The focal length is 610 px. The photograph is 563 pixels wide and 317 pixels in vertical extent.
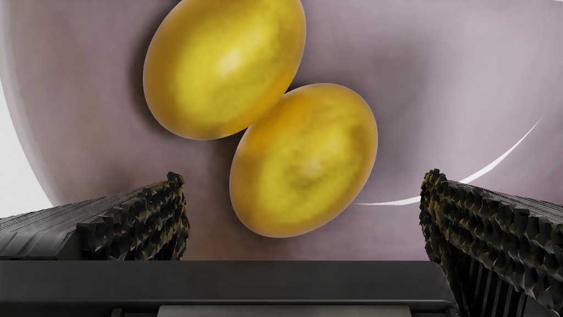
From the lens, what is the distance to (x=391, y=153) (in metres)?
0.23

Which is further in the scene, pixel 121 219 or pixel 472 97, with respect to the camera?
pixel 472 97

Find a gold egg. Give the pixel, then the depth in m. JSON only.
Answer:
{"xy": [293, 167], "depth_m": 0.189}

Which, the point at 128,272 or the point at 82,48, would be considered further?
the point at 82,48

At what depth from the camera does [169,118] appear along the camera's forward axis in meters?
0.19

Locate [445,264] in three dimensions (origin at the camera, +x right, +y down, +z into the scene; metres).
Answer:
(0.038, 0.025, 0.140)

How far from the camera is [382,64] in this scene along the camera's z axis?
219mm

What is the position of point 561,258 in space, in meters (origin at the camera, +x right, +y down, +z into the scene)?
(0.040, 0.014, 0.086)

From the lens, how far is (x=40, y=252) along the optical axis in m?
0.08

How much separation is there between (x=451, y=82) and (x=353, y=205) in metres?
0.06

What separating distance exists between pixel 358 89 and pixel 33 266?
16.2cm

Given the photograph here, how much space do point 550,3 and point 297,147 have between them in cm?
10.4

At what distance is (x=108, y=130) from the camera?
0.642 ft

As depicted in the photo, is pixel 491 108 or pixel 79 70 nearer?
pixel 79 70

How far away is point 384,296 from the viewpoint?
7.2cm

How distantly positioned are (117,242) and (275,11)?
97mm

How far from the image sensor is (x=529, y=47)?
216mm

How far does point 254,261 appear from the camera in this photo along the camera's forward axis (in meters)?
0.08
